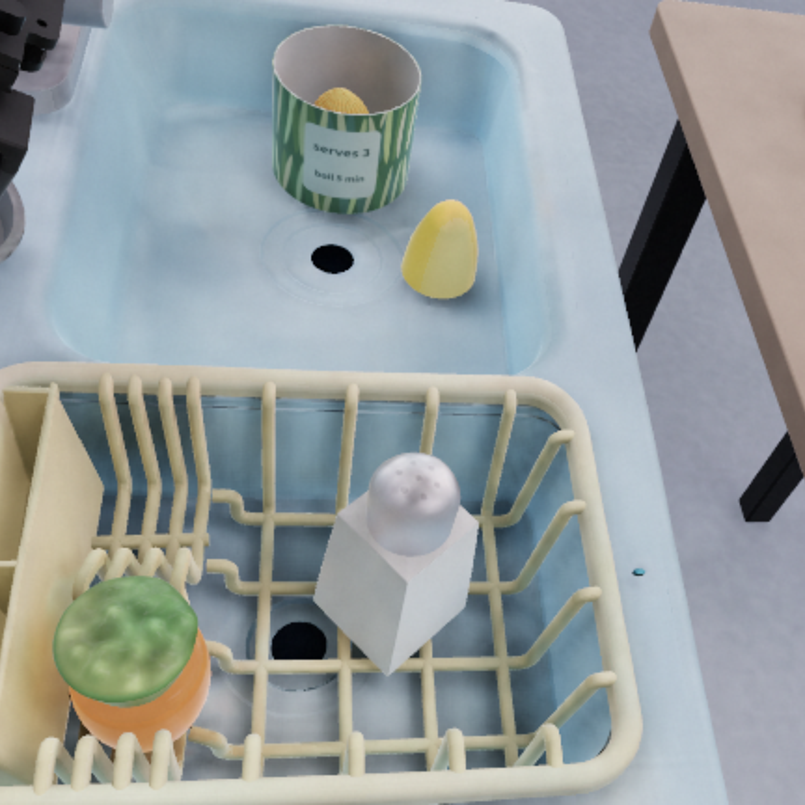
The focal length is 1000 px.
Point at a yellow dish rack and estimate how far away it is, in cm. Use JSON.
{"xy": [27, 481], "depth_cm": 31.6}
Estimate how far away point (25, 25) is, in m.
0.236
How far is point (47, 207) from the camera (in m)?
0.345
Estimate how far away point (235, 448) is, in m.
0.331
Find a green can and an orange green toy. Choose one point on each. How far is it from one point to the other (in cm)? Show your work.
Green can: pixel (315, 163), depth ≈ 42.7 cm
Orange green toy: pixel (151, 636), depth ≈ 24.7 cm
Gap in the image plane ≈ 15.9 cm
Depth gap = 42.7 − 24.7 = 18.0 cm
Distance = √(gap in the image plane² + depth gap²) = √(15.9² + 18.0²) = 24.0 cm
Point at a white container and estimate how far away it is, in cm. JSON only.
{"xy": [397, 589], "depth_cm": 28.1}
